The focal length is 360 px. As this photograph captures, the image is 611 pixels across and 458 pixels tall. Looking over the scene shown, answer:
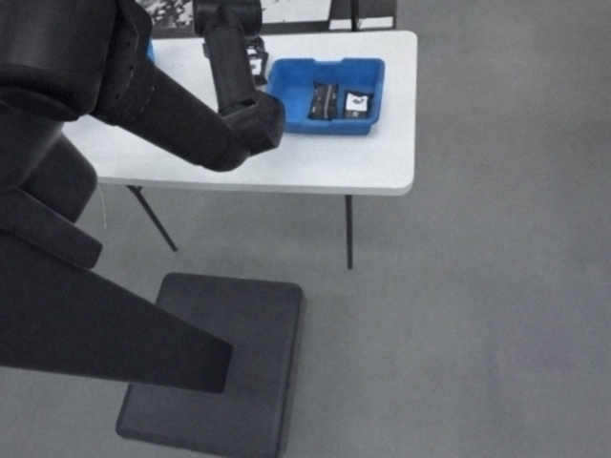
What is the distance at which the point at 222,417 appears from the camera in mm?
1157

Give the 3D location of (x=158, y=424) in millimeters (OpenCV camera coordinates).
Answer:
(-482, 643, 1174)

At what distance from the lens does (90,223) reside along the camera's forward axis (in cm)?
191.3

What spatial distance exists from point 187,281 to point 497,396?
48.44 inches

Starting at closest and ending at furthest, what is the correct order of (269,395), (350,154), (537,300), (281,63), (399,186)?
1. (399,186)
2. (350,154)
3. (281,63)
4. (269,395)
5. (537,300)

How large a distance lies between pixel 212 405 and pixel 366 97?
3.523 feet

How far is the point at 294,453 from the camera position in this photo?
1.30 m

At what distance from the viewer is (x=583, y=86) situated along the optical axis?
187.9cm

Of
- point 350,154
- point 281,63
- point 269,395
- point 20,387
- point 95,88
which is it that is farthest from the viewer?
point 20,387

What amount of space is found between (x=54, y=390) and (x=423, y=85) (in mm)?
2367

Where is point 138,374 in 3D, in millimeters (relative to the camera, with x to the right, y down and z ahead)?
(-344, 301, 736)

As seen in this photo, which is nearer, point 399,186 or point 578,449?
point 399,186

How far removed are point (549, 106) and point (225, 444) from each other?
7.002ft

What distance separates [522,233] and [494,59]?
111.9 centimetres

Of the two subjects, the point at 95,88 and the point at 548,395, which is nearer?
the point at 95,88

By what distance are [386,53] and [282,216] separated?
0.90 metres

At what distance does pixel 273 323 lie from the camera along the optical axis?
1.27m

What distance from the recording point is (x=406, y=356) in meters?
1.40

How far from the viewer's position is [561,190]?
64.06 inches

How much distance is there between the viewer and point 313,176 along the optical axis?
92.6cm

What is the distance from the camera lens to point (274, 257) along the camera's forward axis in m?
1.67

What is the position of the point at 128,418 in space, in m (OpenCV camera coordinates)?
(-0.593, 0.635, 1.195)

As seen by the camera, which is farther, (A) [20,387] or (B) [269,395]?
(A) [20,387]
